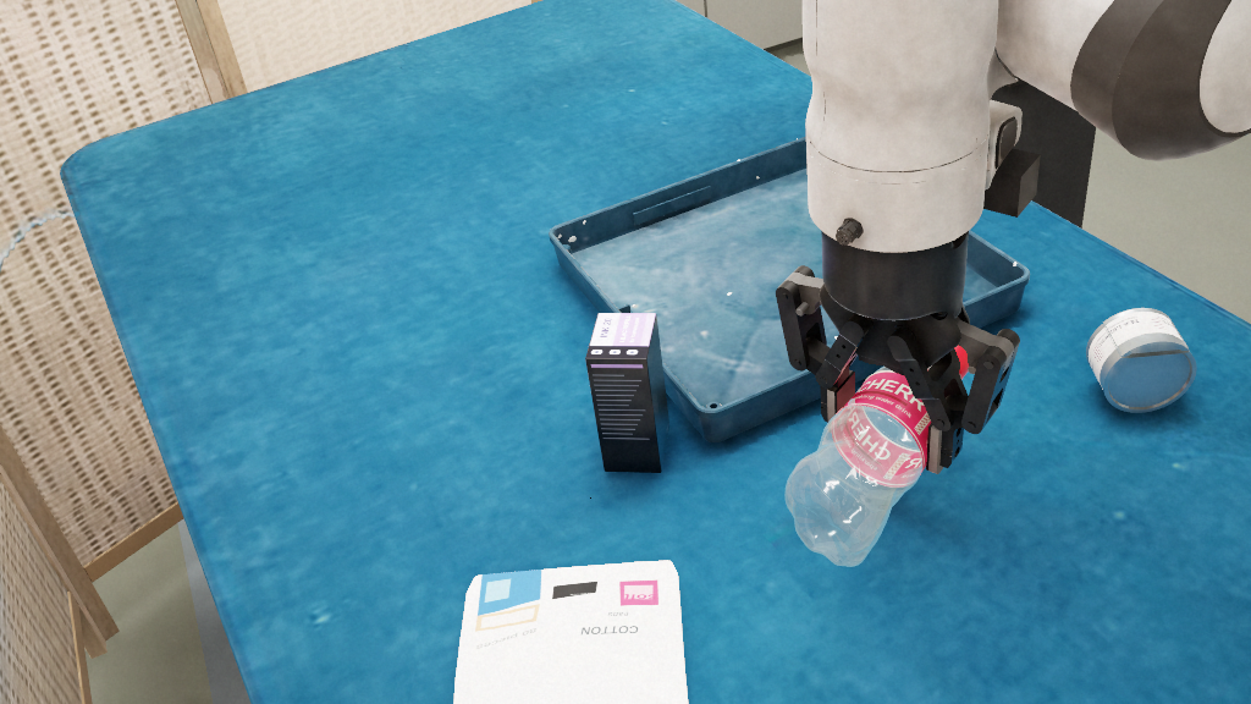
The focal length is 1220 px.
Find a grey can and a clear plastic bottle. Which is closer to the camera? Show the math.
Grey can: at (1136, 378), depth ≈ 78.7 cm
Clear plastic bottle: at (820, 495), depth ≈ 65.5 cm
Depths: 65.5 < 78.7
Answer: clear plastic bottle
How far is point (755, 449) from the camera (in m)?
0.818
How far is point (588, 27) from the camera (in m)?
1.394
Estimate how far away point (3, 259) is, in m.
1.387
